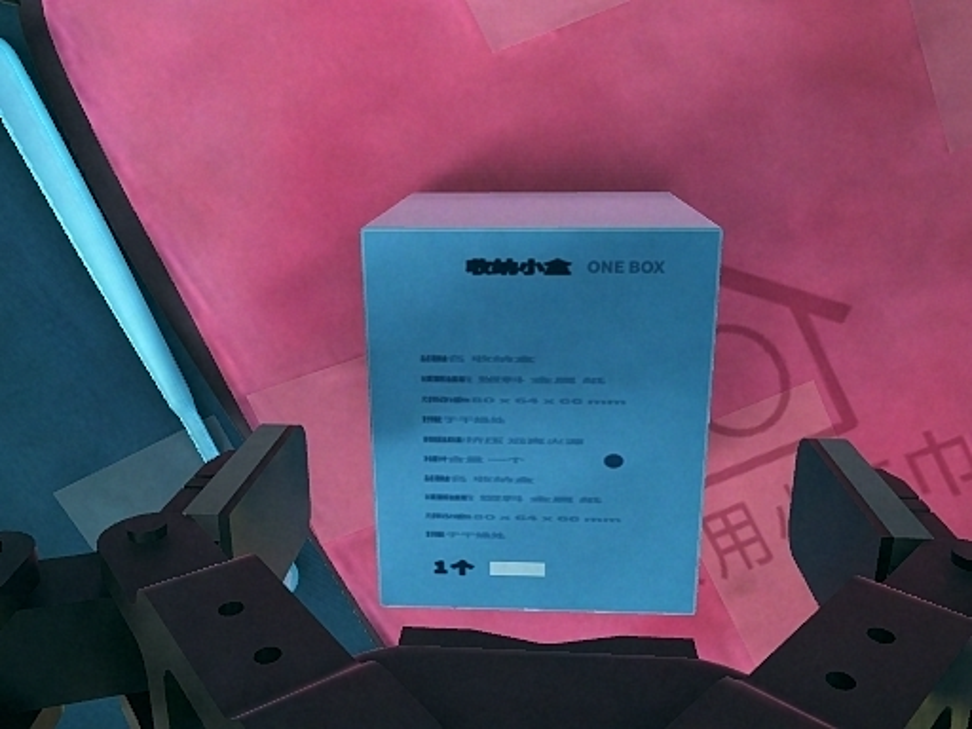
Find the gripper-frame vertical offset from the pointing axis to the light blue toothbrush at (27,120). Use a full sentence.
Measured in the wrist cam image, the light blue toothbrush's vertical distance from the end effector's aim line is 5.9 cm up.
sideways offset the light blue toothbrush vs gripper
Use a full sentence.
The lateral shift required before the jaws line up with the light blue toothbrush is 14.3 cm left.
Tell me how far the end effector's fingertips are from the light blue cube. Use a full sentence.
Measured at the fingertips, my distance to the light blue cube is 2.2 cm.
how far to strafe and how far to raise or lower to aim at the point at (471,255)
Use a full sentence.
Relative to where the gripper currently aims, the point at (471,255) lies 1.5 cm left and 3.5 cm up.
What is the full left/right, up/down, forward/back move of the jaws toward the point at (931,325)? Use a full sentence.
From the current fingertip position, the point at (931,325) is reached by moving 10.7 cm right, 0.4 cm up and 9.6 cm forward.
